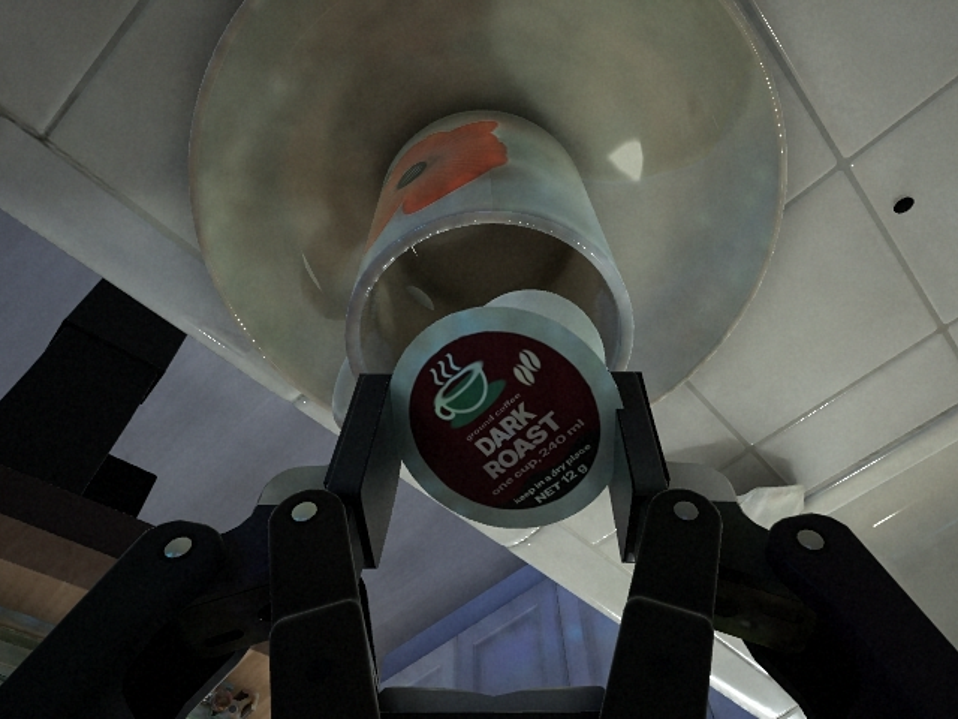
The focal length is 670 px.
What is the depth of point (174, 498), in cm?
158.9
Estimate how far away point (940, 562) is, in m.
0.67
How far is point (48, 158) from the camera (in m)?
0.25
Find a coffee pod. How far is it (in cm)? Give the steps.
Pixel: (535, 384)
Edge pixels: (398, 452), (613, 380)
Span in pixels = sqrt((613 - 398)**2 + (452 - 380)**2) = 227 px
Physical span ~ 5.0 cm
Distance from the camera = focal length * physical span / span in pixels = 670 * 5.0 / 227 = 14.8 cm
